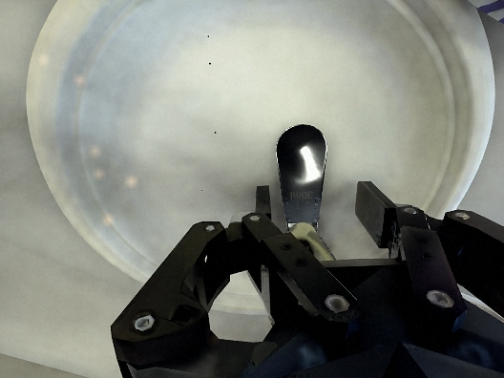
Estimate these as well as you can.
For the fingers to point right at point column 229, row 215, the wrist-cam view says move down.
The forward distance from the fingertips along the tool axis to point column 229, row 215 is 0.4 inches.
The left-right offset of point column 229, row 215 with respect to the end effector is 2.0 inches to the left.
